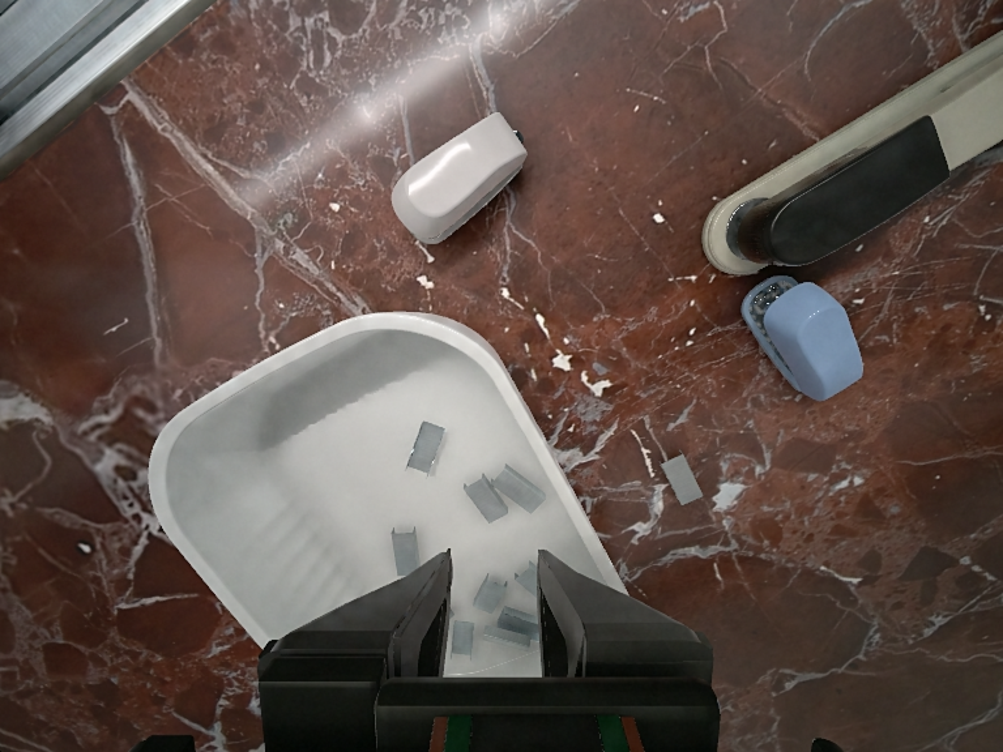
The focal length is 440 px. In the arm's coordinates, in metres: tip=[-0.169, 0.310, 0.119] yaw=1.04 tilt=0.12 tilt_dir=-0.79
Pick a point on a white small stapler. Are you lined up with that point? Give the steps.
White small stapler: pixel (426, 200)
Spot straight below the gripper: (503, 450)
Gap right in the image ~ -0.029 m
Gap up in the image ~ 0.125 m
Image right, in the arm's axes = (cos(yaw), sin(yaw)) = (cos(1.04), sin(1.04)) = (0.506, 0.862)
Image up, in the arm's axes = (-sin(yaw), cos(yaw)) = (-0.862, 0.506)
Move = gap right * image right + gap up * image up = -0.029 * (0.506, 0.862) + 0.125 * (-0.862, 0.506) = (-0.122, 0.038) m
New position = tip + move = (-0.169, 0.310) + (-0.122, 0.038) = (-0.291, 0.348) m
Distance to move = sqrt((-0.122)**2 + 0.038**2) = 0.128 m
Lined up (within 0.02 m)? 0.128 >= 0.02, so no
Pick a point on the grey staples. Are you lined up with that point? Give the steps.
Grey staples: pixel (427, 448)
Spot straight below the gripper: (503, 450)
Gap right in the image ~ -0.042 m
Gap up in the image ~ 0.001 m
Image right, in the arm's axes = (cos(yaw), sin(yaw)) = (cos(1.04), sin(1.04)) = (0.506, 0.862)
Image up, in the arm's axes = (-sin(yaw), cos(yaw)) = (-0.862, 0.506)
Move = gap right * image right + gap up * image up = -0.042 * (0.506, 0.862) + 0.001 * (-0.862, 0.506) = (-0.022, -0.036) m
New position = tip + move = (-0.169, 0.310) + (-0.022, -0.036) = (-0.191, 0.274) m
Distance to move = sqrt((-0.022)**2 + (-0.036)**2) = 0.042 m
Lined up (within 0.02 m)? 0.042 >= 0.02, so no
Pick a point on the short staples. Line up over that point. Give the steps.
Short staples: pixel (678, 475)
Spot straight below the gripper: (503, 450)
Gap right in the image ~ 0.096 m
Gap up in the image ~ -0.012 m
Image right, in the arm's axes = (cos(yaw), sin(yaw)) = (cos(1.04), sin(1.04)) = (0.506, 0.862)
Image up, in the arm's axes = (-sin(yaw), cos(yaw)) = (-0.862, 0.506)
Move = gap right * image right + gap up * image up = 0.096 * (0.506, 0.862) + (-0.012) * (-0.862, 0.506) = (0.059, 0.077) m
New position = tip + move = (-0.169, 0.310) + (0.059, 0.077) = (-0.110, 0.387) m
Distance to move = sqrt(0.059**2 + 0.077**2) = 0.097 m
Already lined up (within 0.02 m)? 0.097 >= 0.02, so no
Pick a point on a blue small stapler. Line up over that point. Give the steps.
Blue small stapler: pixel (815, 357)
Spot straight below the gripper: (503, 450)
Gap right in the image ~ 0.137 m
Gap up in the image ~ 0.062 m
Image right, in the arm's axes = (cos(yaw), sin(yaw)) = (cos(1.04), sin(1.04)) = (0.506, 0.862)
Image up, in the arm's axes = (-sin(yaw), cos(yaw)) = (-0.862, 0.506)
Move = gap right * image right + gap up * image up = 0.137 * (0.506, 0.862) + 0.062 * (-0.862, 0.506) = (0.016, 0.149) m
New position = tip + move = (-0.169, 0.310) + (0.016, 0.149) = (-0.153, 0.459) m
Distance to move = sqrt(0.016**2 + 0.149**2) = 0.150 m
Already lined up (within 0.02 m)? 0.150 >= 0.02, so no
